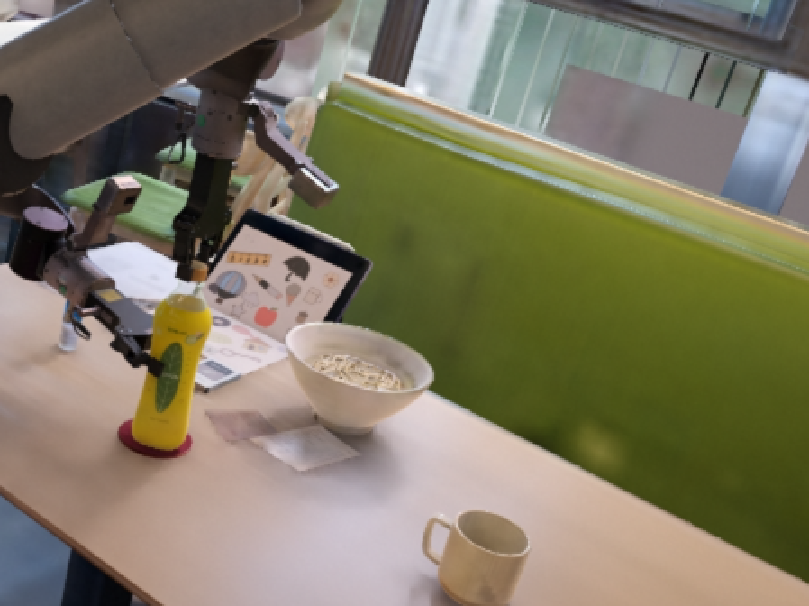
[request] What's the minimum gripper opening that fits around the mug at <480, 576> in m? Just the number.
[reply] 0.11
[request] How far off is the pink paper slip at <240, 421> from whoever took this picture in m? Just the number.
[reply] 1.41
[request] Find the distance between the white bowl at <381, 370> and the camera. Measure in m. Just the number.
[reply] 1.51
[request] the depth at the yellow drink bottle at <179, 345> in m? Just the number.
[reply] 1.24
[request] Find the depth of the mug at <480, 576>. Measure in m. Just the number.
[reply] 1.12
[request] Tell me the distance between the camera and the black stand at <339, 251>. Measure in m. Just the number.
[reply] 1.73
